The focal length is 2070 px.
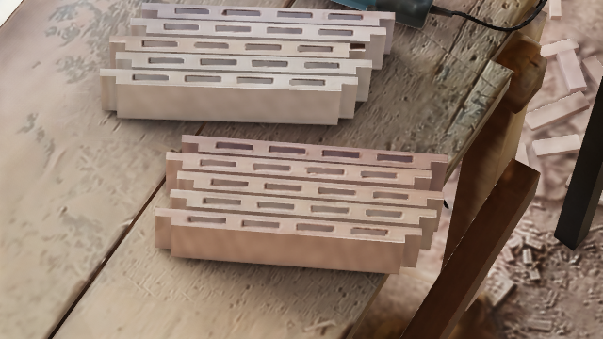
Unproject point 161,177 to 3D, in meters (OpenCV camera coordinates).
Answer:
(-0.181, 0.010, 2.685)

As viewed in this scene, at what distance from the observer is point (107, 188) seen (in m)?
2.672

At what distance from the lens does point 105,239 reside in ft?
8.637

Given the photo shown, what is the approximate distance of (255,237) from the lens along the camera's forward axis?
2.570m

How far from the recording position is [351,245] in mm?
2571

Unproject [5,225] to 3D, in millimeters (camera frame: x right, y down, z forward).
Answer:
(-377, 71, 2636)

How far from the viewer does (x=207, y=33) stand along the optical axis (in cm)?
271.2

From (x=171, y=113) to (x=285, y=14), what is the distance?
20.0 centimetres

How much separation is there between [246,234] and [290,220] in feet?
0.189

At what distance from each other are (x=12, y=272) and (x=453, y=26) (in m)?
0.697

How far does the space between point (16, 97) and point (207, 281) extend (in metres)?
0.374

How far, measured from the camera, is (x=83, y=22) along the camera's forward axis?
281.0 centimetres

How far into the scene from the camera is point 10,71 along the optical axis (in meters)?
2.762

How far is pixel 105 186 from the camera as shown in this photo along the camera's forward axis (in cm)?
267.4
